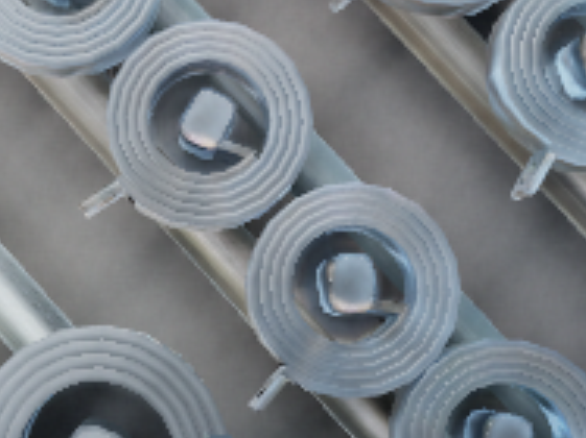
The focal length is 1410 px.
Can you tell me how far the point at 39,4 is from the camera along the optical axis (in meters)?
0.150

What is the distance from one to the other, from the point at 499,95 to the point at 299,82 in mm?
21

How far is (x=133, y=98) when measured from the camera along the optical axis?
14.2cm

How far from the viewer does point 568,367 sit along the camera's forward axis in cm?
14.4

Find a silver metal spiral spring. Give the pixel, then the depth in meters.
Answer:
(101, 10), 0.143 meters

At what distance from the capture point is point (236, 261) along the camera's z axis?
0.149m

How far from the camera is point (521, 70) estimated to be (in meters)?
0.146

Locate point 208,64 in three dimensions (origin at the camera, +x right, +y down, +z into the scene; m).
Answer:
(-0.009, -0.016, 0.146)

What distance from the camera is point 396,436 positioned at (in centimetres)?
14.4

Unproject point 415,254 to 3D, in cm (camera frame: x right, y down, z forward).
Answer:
(1.2, 0.4, 14.4)

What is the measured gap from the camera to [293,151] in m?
0.143

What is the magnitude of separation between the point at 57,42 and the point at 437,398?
5.2 cm

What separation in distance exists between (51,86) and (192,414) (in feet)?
0.175

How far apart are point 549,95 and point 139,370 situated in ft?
0.193

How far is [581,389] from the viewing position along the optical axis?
14.4 centimetres
